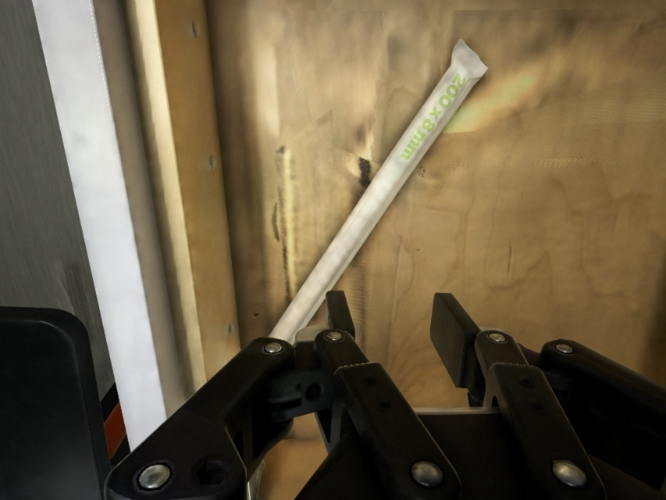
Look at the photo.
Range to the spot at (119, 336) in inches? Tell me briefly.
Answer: Roughly 6.7 inches from the viewpoint.
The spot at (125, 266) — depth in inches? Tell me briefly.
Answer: About 6.4 inches from the camera.
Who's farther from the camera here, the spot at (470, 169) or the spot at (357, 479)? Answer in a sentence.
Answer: The spot at (470, 169) is further away.
